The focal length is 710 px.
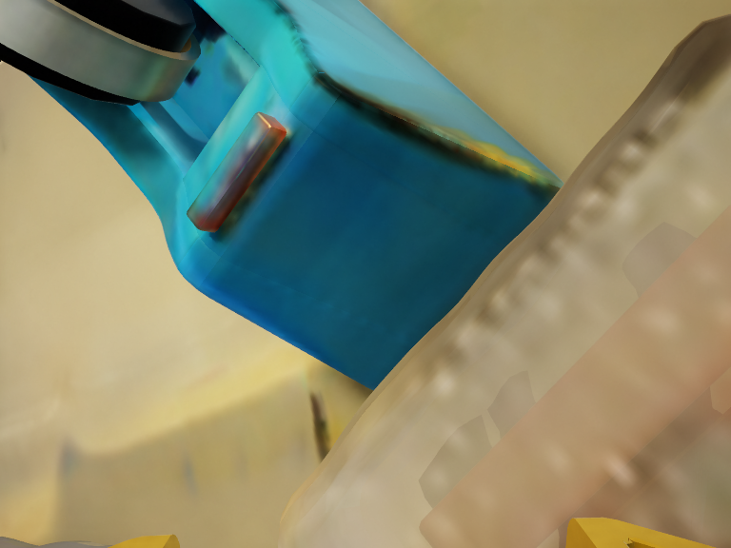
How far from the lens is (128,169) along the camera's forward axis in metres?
0.187

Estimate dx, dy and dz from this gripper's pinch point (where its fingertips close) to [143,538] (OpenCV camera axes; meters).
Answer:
(-0.028, -0.004, -0.006)

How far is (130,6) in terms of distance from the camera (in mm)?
161

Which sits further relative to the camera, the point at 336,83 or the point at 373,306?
the point at 373,306

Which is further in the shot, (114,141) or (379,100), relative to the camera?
(114,141)

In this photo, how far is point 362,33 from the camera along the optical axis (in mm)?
186

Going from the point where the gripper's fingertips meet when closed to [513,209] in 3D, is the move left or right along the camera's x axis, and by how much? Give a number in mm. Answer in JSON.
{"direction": "right", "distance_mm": 35}

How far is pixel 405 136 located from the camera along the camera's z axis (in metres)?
0.152

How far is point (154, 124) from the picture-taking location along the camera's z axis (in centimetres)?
18.9

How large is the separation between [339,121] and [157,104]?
82 mm

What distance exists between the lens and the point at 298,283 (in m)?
0.166

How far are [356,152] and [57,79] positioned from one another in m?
0.072

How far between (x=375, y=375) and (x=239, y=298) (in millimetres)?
50

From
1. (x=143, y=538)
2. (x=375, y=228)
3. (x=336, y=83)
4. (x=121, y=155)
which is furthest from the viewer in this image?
(x=121, y=155)

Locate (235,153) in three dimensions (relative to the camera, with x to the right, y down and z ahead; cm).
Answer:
(-2.7, -2.5, 14.5)

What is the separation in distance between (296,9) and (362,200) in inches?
1.97

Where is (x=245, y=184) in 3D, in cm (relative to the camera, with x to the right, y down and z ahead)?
(-2.5, -1.9, 14.8)

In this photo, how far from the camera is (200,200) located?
150 millimetres

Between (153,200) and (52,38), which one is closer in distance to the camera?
(52,38)

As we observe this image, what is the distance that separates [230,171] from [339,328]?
5.3 cm

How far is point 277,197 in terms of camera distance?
150 mm

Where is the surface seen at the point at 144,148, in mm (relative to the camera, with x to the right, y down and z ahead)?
(-57, -32, 184)

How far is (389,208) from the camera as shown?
162 mm

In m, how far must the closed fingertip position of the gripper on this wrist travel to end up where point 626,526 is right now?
0.031

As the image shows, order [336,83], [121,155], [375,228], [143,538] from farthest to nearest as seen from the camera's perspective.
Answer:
[121,155] > [375,228] > [336,83] > [143,538]

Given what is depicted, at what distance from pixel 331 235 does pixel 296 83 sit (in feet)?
0.113
